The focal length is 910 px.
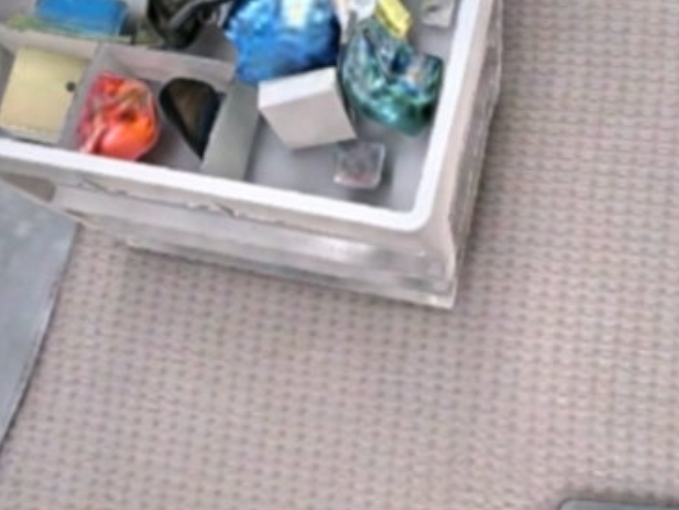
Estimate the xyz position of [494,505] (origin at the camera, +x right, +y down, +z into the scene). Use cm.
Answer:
(9.1, 14.5, 53.7)

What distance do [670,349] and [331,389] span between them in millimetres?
205

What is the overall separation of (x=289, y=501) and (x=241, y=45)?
1.004 ft

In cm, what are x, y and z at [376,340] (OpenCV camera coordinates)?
(2.3, 5.2, 56.4)

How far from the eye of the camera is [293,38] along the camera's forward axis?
1.127 ft

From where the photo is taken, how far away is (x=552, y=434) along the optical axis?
539mm

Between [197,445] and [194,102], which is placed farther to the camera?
[197,445]

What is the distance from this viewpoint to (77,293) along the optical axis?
23.55 inches

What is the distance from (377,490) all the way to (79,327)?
214 millimetres

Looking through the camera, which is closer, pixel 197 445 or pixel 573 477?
pixel 573 477

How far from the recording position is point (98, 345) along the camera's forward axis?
591 millimetres

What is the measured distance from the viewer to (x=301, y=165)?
0.392 meters

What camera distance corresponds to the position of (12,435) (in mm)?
589

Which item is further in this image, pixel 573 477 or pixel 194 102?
pixel 573 477

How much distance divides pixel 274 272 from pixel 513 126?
17.7cm

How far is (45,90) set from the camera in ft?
1.291

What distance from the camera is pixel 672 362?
21.07 inches
